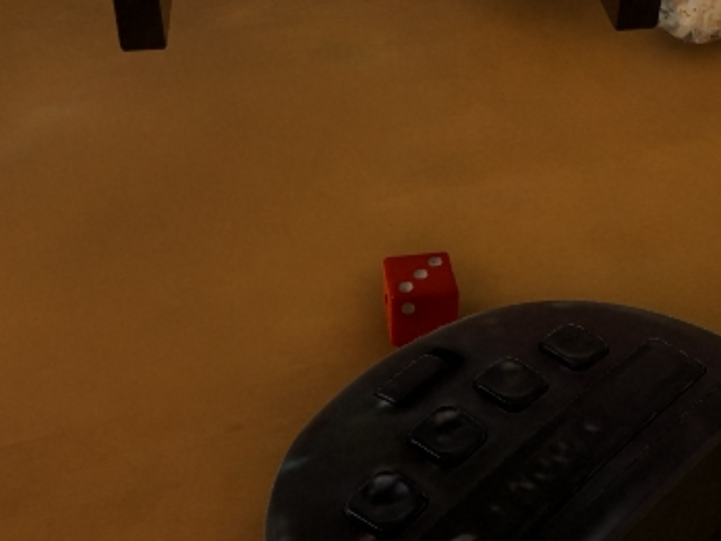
Depth check: is point (x=690, y=517) in front of point (x=137, y=150) from the camera's point of view?
Yes
Guess how far point (x=552, y=307) is from the lens. Measure in inches. Just the number.
8.2
Estimate the camera's range to the black half-moon-shaped gadget at (x=624, y=488). Measure in inches. Just the number.
6.7
Is point (x=603, y=191) more distant from the camera than 20 inches?
No
Could you estimate how far point (x=307, y=156) is from the camera? Measure in inches. Just the number.
12.3
Which of these is closer to the viewer: point (x=485, y=71) or point (x=226, y=481)?
point (x=226, y=481)
If you stretched a string from point (x=137, y=150) straight to the black half-moon-shaped gadget at (x=624, y=488), how long would it be? Measure in inches. Just the number.
7.3
Find the real distance, not the image one, between point (x=485, y=71) and point (x=226, y=481). Measure in inches. Just the number.
6.5
